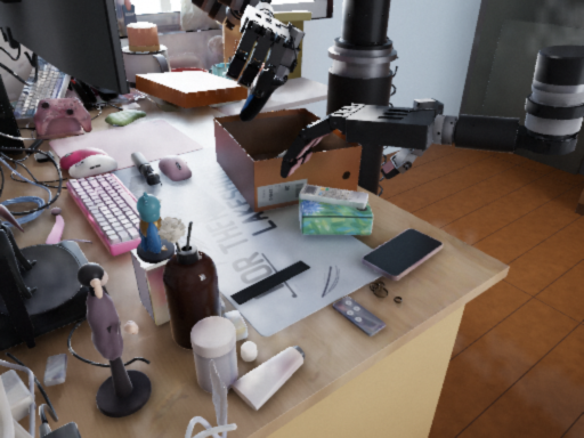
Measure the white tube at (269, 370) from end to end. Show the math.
Physical size ≈ 9.6 cm
Endpoints: (242, 399), (293, 347)
Size in pixels = √((293 − 242)² + (399 − 347)²) = 73 px
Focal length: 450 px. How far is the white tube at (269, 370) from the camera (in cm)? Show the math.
Depth = focal length × physical size ÷ size in pixels = 450 × 9.6 ÷ 73 = 59.2 cm
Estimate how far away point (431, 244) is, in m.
0.866
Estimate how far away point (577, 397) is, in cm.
147.3
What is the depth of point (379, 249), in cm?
84.6
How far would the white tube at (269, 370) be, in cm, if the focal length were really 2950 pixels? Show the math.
Depth = focal length × physical size ÷ size in pixels = 2950 × 9.6 ÷ 73 = 387.9 cm
